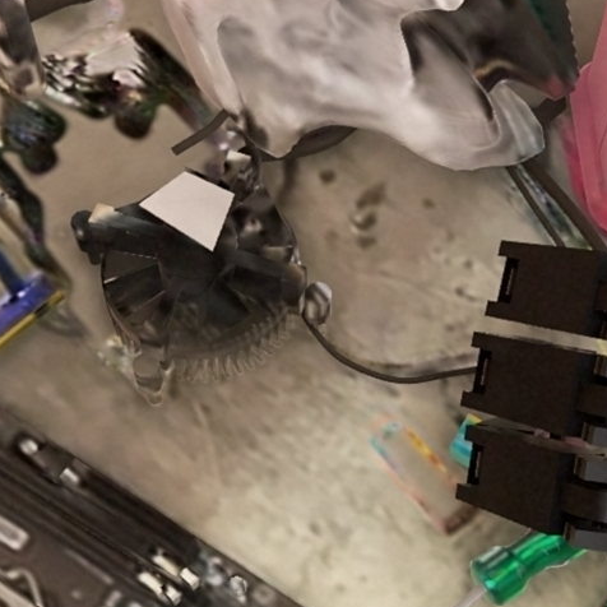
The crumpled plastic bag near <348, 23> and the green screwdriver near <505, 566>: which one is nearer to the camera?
the green screwdriver
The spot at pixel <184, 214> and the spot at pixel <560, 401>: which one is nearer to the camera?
the spot at pixel <560, 401>
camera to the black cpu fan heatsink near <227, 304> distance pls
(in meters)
about 0.572 meters
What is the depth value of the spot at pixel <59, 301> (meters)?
about 0.610 meters
